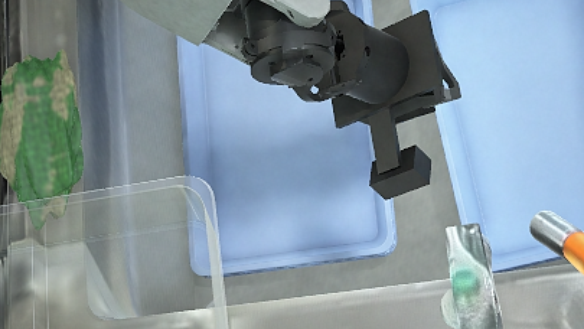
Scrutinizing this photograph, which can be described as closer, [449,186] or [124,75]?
[124,75]

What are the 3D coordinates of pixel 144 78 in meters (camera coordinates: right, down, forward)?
(-0.139, -0.081, 1.103)

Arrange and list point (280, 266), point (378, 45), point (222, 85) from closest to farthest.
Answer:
point (378, 45)
point (280, 266)
point (222, 85)

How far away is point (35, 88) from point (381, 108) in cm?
27.8

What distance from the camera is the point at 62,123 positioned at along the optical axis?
3.057 feet

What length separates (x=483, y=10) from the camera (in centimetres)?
113.7

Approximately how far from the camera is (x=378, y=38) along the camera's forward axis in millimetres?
890

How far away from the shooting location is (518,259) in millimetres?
1046

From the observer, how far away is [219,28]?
865mm

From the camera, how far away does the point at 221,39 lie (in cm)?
86.2

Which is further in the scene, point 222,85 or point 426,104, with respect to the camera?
point 222,85

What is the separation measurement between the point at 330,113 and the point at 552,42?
0.228 meters

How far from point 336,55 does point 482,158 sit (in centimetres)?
25.9

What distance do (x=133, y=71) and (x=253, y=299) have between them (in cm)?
25.6

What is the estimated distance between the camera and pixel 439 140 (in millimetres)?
1147

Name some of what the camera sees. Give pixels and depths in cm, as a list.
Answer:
- clear plastic box (146, 273): 89.7 cm

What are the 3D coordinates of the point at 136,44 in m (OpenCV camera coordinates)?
(-0.146, -0.113, 1.094)

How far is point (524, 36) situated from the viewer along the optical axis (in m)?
1.122
